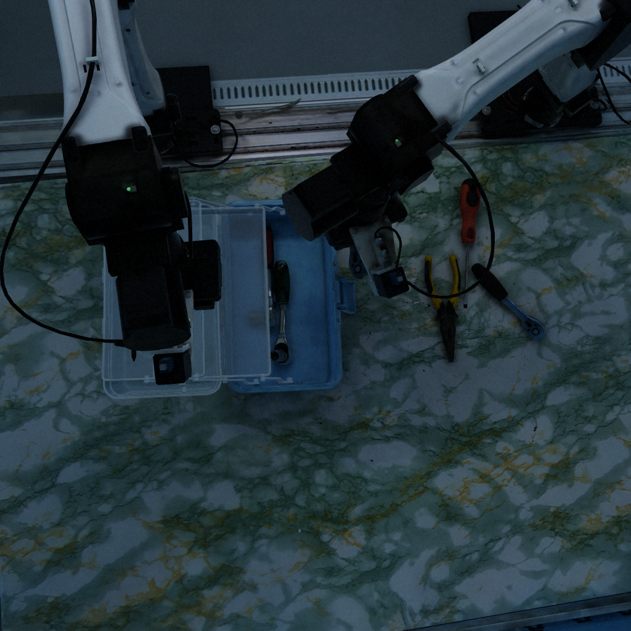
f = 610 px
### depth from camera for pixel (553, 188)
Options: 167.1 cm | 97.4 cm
97.4 cm

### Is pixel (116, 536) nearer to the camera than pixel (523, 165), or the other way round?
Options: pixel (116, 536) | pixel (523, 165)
pixel (116, 536)

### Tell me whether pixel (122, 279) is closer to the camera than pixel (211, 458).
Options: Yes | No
Yes

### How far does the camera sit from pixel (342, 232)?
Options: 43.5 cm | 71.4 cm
71.4 cm

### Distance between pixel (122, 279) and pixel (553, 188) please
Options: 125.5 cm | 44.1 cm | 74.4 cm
74.4 cm

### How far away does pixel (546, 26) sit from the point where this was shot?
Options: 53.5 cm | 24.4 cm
53.5 cm

